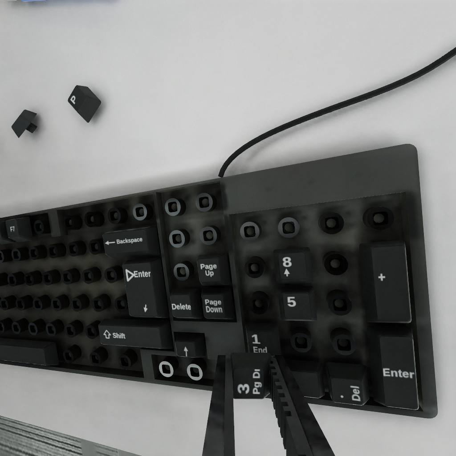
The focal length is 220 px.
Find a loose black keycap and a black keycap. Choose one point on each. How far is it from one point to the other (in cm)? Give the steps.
Loose black keycap: pixel (82, 95), depth ≈ 14.9 cm
Black keycap: pixel (256, 379), depth ≈ 9.3 cm
Offset in the image plane ≈ 19.0 cm
Depth offset = 14.9 - 9.3 = 5.6 cm
Total distance = √(offset in the image plane² + depth offset²) = √(19.0² + 5.6²) = 19.8 cm
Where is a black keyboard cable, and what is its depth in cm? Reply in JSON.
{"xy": [344, 103], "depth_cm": 10.7}
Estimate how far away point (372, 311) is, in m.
0.101
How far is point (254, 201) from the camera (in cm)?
11.7
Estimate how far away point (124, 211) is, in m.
0.146
